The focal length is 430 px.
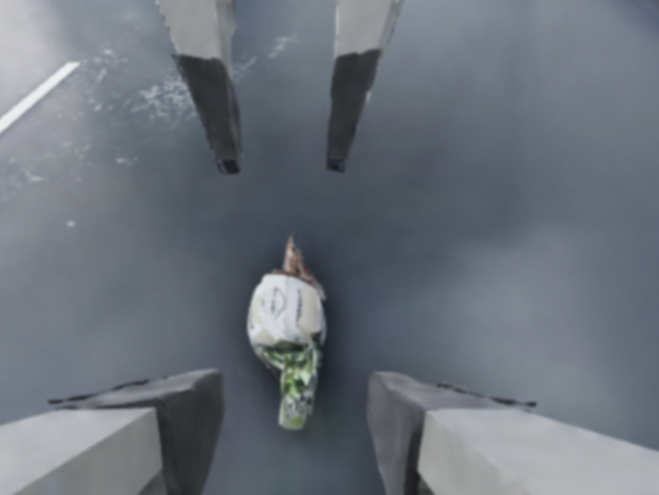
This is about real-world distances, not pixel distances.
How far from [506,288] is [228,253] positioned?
9.3 cm

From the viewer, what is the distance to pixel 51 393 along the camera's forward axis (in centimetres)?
10.9

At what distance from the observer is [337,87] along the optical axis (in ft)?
0.407

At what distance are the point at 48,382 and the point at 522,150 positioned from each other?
0.202m

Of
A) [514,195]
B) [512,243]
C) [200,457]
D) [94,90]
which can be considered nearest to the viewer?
[200,457]

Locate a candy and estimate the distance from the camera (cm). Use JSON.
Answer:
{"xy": [299, 393], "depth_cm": 9.7}

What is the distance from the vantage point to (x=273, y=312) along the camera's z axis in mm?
112

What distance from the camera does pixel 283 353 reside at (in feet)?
0.366

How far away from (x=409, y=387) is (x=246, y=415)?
56 millimetres

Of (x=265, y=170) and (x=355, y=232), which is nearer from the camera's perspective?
(x=355, y=232)

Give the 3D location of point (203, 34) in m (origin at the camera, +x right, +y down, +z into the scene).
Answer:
(-0.035, -0.057, 0.122)

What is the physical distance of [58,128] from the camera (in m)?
0.220

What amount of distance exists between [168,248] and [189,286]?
0.022 meters

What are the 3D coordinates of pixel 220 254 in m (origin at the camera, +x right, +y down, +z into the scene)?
(-0.038, 0.003, 0.150)

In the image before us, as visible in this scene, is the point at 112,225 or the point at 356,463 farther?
the point at 112,225

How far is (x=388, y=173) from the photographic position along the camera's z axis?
7.45 inches

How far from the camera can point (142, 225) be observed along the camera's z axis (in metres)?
0.162

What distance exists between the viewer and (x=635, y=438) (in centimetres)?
10.4
